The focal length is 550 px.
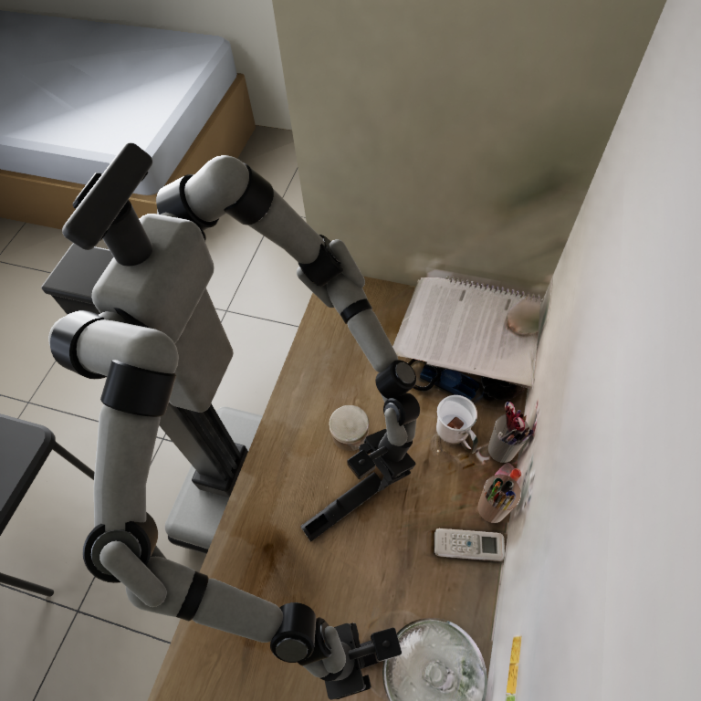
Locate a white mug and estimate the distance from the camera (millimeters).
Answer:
[455, 404], 1251 millimeters

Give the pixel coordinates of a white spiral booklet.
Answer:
[437, 334]

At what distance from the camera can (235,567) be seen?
114.4 centimetres

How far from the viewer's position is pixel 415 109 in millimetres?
1064

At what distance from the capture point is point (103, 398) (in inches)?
29.12

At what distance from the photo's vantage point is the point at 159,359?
0.741m

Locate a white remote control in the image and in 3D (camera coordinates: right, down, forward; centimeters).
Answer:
[459, 540], at (22.5, 39.2, 113.4)

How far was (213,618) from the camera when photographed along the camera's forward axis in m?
0.772

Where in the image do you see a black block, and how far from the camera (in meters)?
(328, 513), 1.180 meters

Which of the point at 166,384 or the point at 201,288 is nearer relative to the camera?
the point at 166,384

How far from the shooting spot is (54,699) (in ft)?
5.513

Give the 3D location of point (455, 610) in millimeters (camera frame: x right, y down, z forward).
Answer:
(206, 511, 1083)

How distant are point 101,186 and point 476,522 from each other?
94.5cm

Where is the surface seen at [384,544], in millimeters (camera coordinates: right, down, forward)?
(72, 407, 1155)

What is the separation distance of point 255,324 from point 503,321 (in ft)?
4.341

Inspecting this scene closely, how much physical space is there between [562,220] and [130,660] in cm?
178.5

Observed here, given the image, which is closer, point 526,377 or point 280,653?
point 280,653

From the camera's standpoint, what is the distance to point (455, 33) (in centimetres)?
92.6

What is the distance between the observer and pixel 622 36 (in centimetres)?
85.8

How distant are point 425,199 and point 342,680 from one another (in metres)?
0.967

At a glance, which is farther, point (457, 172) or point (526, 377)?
point (526, 377)
